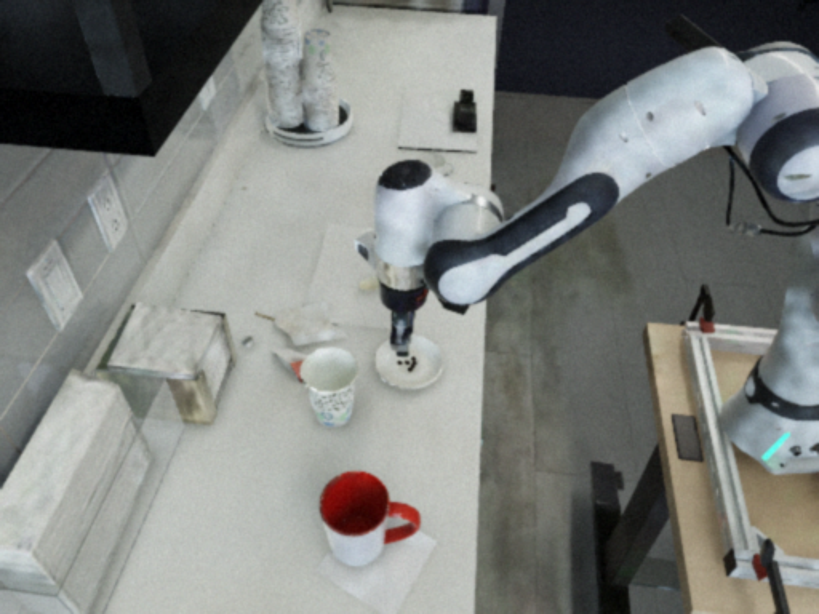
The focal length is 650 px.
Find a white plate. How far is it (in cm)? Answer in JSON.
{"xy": [405, 379], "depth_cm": 110.7}
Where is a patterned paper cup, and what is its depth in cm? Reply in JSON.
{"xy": [328, 400], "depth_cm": 97.3}
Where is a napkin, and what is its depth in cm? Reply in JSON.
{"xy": [368, 586], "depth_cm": 86.7}
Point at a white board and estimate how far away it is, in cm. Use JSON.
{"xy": [423, 125], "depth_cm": 168.5}
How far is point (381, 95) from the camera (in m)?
1.80
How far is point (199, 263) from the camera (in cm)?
130.5
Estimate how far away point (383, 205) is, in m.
0.85
